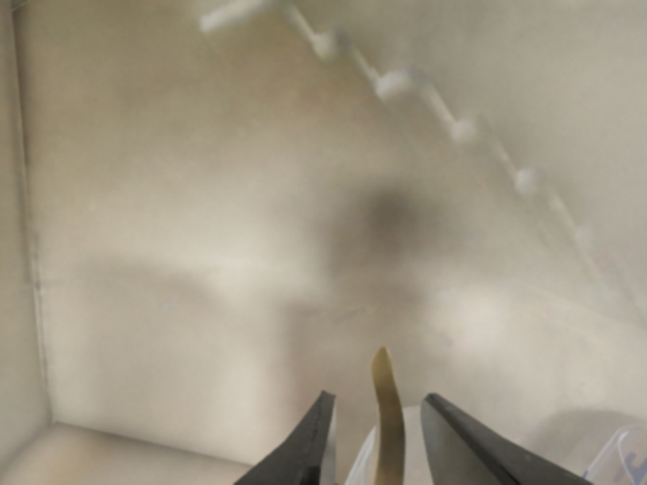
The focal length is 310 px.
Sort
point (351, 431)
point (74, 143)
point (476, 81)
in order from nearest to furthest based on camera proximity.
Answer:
point (476, 81) < point (74, 143) < point (351, 431)

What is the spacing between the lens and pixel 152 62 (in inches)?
4.71

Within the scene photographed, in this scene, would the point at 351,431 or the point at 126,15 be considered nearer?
the point at 126,15

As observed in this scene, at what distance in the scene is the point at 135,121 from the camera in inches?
5.03

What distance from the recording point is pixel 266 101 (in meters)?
0.12

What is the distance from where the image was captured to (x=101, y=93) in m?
0.13

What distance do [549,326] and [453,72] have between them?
11.5cm

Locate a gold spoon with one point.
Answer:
(391, 470)

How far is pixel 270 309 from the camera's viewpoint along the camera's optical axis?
149 millimetres

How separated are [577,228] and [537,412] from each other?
0.10 metres

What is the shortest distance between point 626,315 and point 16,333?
0.27m

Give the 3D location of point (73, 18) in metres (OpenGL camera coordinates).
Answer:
(-0.088, 0.079, -0.118)

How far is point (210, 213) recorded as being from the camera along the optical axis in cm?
13.7

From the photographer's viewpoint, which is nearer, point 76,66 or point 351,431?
point 76,66

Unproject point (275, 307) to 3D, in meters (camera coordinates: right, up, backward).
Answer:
(-0.021, -0.030, -0.148)

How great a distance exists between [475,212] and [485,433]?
8.1cm

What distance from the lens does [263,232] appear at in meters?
0.14

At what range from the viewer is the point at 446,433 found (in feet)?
0.25
